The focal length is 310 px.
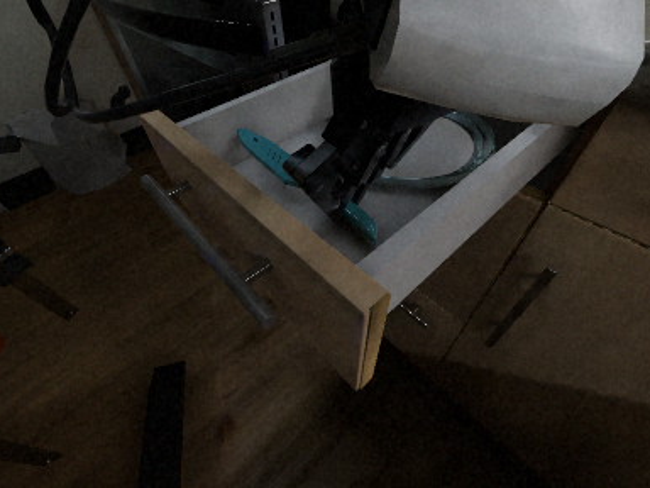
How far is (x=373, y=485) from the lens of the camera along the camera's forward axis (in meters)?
0.746

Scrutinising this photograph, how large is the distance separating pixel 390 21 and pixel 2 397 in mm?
1400

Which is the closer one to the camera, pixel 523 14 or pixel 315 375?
pixel 523 14

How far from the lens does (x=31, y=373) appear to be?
0.939 metres

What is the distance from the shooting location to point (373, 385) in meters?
0.893

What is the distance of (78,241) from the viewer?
131.2 cm

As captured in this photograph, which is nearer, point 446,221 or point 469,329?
point 446,221

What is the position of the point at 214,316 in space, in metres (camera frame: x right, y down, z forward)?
(-0.390, 0.251, 1.052)

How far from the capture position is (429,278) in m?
0.580

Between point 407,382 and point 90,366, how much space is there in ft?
3.234

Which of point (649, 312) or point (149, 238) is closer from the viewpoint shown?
point (649, 312)

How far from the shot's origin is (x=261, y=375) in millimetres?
919

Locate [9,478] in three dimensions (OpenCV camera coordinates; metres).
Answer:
(-0.828, 0.614, 0.763)

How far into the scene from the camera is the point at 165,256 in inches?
48.64

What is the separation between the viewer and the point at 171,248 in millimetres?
1264

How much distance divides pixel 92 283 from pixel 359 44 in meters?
1.410

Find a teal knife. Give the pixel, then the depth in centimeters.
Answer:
(366, 226), 26.9 centimeters

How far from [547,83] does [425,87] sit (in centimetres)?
2.8
